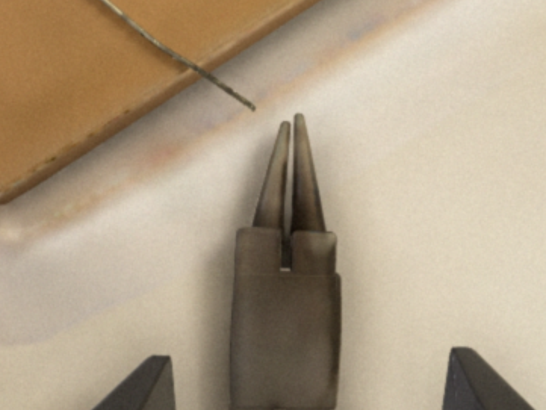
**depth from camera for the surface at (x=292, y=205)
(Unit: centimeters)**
12.4 centimetres

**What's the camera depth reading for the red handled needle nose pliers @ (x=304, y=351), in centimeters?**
12.0 centimetres

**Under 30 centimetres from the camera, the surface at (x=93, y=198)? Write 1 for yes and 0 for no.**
1

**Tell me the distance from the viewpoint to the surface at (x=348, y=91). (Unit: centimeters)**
13.0 centimetres

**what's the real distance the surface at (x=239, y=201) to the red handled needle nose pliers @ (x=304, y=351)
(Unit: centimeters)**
2.7 centimetres

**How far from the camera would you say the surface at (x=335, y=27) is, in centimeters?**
13.0 centimetres

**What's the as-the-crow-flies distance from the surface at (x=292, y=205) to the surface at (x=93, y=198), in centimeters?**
3.2 centimetres

